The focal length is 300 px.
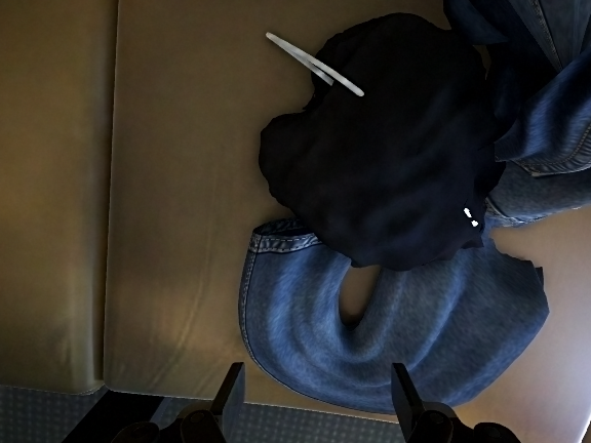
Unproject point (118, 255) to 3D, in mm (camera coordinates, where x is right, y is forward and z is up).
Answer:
(-177, 326, -35)

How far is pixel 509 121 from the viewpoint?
0.673 feet

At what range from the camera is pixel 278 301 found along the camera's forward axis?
25.5 cm

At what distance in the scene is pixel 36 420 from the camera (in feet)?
3.022

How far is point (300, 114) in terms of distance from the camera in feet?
0.867

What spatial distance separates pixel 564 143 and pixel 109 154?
38.4 centimetres

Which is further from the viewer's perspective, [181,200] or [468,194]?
[181,200]

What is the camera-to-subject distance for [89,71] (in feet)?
0.993

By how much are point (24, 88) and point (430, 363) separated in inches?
17.59

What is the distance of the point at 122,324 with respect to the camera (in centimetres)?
34.0

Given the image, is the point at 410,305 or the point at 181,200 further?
the point at 181,200

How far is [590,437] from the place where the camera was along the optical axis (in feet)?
1.132

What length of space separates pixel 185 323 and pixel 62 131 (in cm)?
21.9

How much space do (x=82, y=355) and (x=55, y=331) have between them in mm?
38

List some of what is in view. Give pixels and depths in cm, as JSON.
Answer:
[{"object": "white cord", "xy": [282, 44], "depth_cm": 24.4}, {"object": "dark cloth", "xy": [409, 139], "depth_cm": 18.8}]

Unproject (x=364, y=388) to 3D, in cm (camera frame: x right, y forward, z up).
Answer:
(6.9, 29.1, -16.3)

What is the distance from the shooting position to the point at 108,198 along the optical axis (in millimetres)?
338
